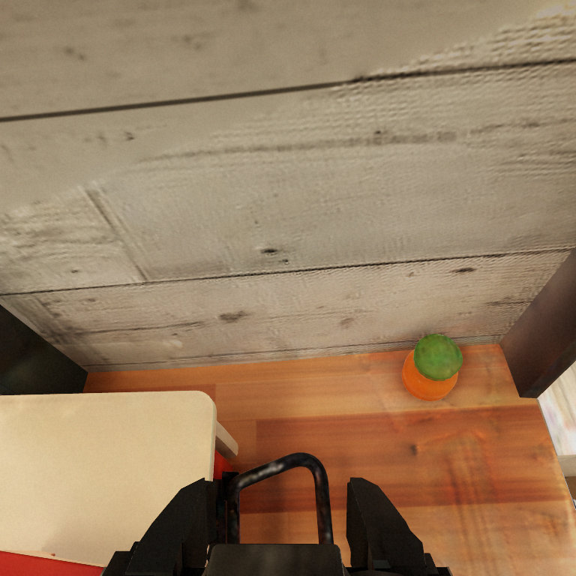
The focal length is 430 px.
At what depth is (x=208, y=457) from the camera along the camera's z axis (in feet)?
0.69

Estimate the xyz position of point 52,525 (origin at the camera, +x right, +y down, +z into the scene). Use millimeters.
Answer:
(-109, 110, 202)

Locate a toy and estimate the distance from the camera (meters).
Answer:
(430,365), 0.283 meters

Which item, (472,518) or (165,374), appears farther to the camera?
(165,374)

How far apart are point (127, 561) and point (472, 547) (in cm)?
23.2

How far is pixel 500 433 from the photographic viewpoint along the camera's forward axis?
0.30m

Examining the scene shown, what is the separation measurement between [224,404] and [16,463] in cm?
14.1

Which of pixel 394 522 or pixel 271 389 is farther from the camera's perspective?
pixel 271 389

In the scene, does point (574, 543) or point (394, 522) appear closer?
point (394, 522)

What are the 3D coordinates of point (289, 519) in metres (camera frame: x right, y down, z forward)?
(0.001, 0.151, 0.284)

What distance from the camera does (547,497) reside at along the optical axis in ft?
0.91

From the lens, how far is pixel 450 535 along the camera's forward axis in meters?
0.27

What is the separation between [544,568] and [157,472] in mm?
235

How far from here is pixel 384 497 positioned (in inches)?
5.84

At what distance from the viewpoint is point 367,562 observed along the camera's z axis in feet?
0.41

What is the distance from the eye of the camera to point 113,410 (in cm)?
22.8

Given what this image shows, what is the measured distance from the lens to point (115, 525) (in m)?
0.20

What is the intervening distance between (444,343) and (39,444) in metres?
0.24
